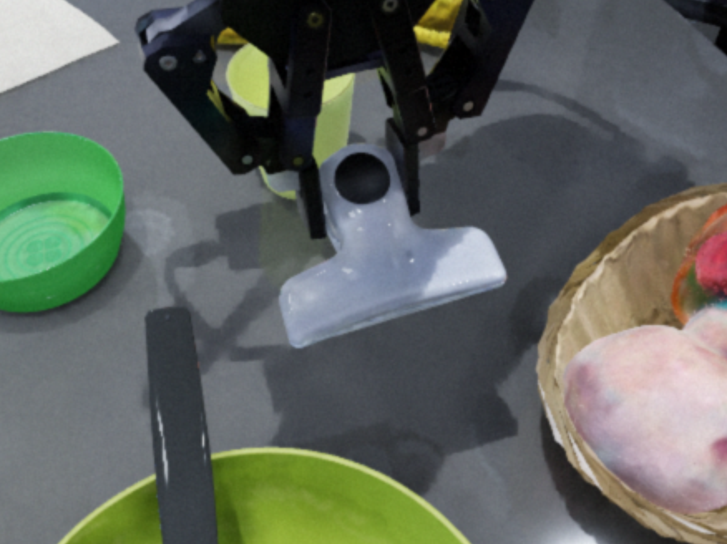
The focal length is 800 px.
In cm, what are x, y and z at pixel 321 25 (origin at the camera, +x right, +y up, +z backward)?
(-1.3, 7.8, -25.2)

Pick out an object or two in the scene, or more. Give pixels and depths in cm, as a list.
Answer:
- dark utensil (178,370): 31.5 cm
- green bowl (47,196): 52.0 cm

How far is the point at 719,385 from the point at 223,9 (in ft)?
0.81

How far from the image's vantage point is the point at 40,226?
19.97 inches

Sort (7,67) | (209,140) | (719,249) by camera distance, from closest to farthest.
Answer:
(209,140) < (719,249) < (7,67)

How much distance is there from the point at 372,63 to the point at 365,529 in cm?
19.0

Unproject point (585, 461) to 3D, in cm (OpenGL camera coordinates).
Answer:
(9.3, -8.0, -34.5)

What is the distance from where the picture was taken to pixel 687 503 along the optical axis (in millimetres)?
337

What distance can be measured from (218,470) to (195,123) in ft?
0.46

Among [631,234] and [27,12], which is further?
[27,12]

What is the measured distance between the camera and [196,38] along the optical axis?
0.825 ft

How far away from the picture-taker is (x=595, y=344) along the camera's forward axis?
1.234 ft

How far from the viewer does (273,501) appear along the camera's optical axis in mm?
341

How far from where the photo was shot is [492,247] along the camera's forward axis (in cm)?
31.8

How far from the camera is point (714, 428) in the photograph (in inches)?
13.03

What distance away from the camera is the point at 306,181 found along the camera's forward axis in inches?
11.92

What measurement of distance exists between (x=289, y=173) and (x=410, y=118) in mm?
50

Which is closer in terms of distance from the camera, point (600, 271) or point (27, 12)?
point (600, 271)
